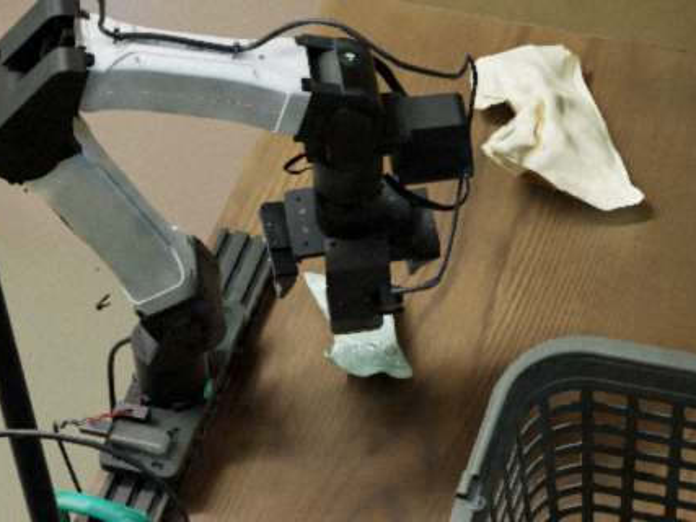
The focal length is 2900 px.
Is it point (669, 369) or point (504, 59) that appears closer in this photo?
point (669, 369)

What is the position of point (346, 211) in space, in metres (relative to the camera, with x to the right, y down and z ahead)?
(-0.001, -0.040, 2.344)

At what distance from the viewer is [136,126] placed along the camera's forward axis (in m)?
3.467

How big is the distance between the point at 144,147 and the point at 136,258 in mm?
1158

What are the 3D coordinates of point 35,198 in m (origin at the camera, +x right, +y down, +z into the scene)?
(-0.391, -0.078, 3.623)

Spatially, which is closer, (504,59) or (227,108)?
(227,108)

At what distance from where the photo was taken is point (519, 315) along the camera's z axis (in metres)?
2.592

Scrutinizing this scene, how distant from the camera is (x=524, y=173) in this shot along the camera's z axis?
2.635 m

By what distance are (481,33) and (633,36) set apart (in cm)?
14.8

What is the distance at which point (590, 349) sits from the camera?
2.196 metres

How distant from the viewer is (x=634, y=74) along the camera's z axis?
109.83 inches

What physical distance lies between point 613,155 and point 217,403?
0.459m

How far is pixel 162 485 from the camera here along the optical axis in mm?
1798

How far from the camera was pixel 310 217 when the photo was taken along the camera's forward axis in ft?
7.856

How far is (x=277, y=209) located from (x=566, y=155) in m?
0.366

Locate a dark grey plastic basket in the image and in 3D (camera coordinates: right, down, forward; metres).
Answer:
(677,382), at (0.248, 0.092, 2.191)

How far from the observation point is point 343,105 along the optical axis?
223.4 cm

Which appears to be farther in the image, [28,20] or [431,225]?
[431,225]
